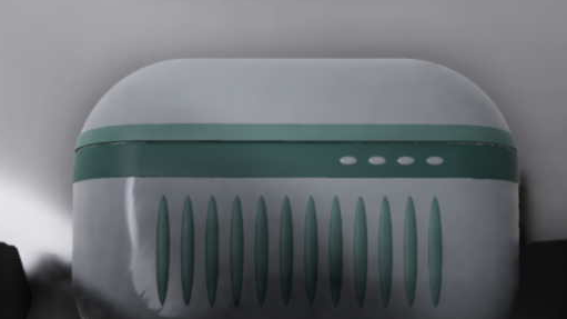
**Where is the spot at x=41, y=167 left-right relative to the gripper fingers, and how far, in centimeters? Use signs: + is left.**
+3.5

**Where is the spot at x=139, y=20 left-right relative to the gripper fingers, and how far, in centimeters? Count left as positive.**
+2.0

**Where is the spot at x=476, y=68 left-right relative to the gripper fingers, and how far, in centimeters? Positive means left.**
-3.3

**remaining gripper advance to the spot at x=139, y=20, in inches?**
1.0

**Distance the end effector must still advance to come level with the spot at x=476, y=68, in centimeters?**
2.1

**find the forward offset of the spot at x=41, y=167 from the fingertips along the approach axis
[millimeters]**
13

